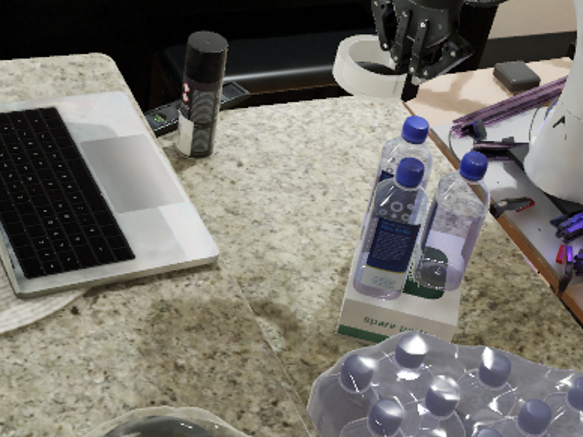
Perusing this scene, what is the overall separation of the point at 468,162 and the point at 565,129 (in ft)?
1.76

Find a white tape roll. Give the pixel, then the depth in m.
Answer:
[358,75], 1.197 m

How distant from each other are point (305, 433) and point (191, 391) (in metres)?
0.12

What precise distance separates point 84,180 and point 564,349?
62.1cm

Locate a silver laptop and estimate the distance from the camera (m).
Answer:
(105, 212), 1.187 m

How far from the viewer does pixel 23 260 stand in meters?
1.11

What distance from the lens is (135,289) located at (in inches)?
44.37

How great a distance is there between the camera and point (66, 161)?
1.24 metres

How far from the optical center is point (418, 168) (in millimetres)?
1148

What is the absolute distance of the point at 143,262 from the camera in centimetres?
113.8

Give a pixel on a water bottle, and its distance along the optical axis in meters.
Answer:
[403, 233], 1.175 meters

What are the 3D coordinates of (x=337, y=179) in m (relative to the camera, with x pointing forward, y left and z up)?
(1.517, -0.065, 0.055)

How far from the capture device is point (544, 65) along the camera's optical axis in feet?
6.84

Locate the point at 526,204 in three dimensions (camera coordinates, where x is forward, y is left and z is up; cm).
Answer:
(170.5, -37.9, 2.2)

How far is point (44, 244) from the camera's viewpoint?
1.13 m

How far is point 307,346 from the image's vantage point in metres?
1.26
